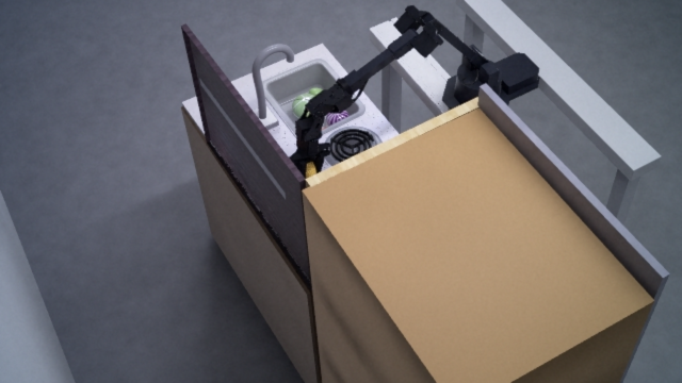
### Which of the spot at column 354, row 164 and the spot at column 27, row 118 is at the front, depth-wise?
The spot at column 354, row 164.

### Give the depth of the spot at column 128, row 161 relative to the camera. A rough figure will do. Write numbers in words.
Two hundred ninety-one centimetres.

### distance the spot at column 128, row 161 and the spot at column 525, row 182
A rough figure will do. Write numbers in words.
One hundred fifty-six centimetres.

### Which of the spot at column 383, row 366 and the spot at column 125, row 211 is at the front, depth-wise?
The spot at column 383, row 366.

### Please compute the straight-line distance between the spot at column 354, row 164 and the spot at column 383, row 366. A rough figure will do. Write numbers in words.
Thirty-six centimetres.

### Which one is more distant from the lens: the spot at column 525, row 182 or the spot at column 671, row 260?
The spot at column 671, row 260.

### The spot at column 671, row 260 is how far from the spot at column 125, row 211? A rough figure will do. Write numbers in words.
One hundred fifty-three centimetres.

